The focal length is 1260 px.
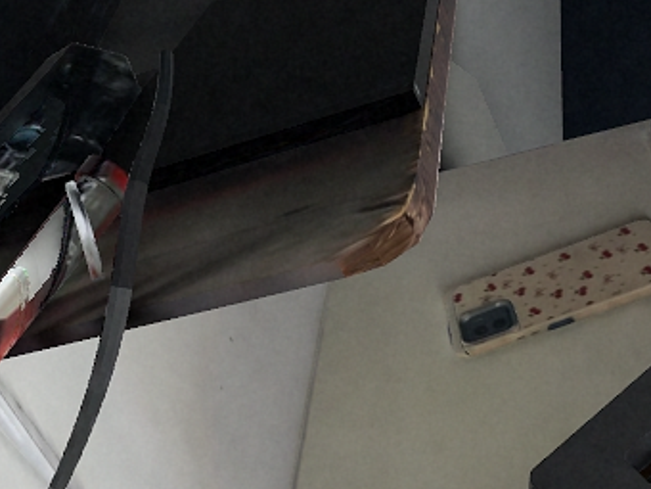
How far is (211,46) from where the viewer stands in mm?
566

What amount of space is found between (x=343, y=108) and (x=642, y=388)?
0.237m

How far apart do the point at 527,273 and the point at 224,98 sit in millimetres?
543

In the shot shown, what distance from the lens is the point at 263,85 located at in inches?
20.35

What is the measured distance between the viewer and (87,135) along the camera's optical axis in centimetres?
52.1

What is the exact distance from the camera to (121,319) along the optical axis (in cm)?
44.9

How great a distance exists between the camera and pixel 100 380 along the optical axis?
45.0cm

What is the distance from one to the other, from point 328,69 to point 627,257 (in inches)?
21.24

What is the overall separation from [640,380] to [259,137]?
248 millimetres

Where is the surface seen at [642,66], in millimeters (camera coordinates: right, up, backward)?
(626, 352, -2497)

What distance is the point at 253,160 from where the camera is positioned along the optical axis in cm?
49.4

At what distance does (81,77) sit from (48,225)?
0.323 feet

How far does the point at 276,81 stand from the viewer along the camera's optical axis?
1.688 ft

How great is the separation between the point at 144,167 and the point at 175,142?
5.5 cm

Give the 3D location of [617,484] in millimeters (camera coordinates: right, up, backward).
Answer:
(137, -113, -598)

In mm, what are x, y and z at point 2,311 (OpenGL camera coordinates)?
(-116, -24, -455)

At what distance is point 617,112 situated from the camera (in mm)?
2419

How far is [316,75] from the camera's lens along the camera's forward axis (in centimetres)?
50.4
